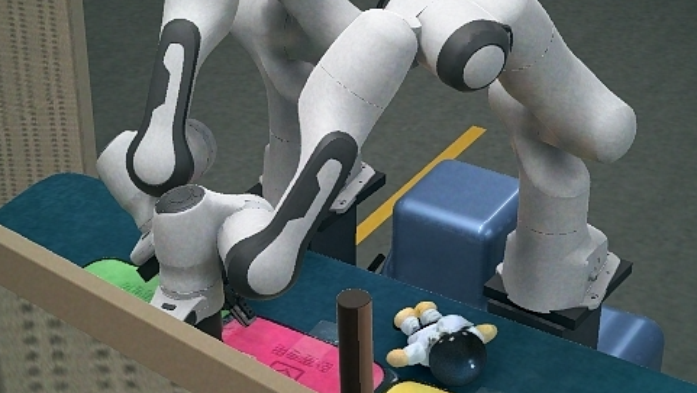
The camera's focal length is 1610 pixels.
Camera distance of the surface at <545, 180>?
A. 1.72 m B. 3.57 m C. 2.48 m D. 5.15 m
C
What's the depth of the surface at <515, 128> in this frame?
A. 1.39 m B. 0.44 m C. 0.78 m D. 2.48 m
D
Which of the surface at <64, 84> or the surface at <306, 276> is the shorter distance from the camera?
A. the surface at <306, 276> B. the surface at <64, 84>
A
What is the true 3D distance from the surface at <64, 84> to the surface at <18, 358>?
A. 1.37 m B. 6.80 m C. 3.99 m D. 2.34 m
D
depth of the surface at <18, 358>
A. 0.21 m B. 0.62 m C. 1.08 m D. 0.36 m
C
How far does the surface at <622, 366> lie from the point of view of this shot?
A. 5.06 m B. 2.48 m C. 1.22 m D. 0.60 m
B
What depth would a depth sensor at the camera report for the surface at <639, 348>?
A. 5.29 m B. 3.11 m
B
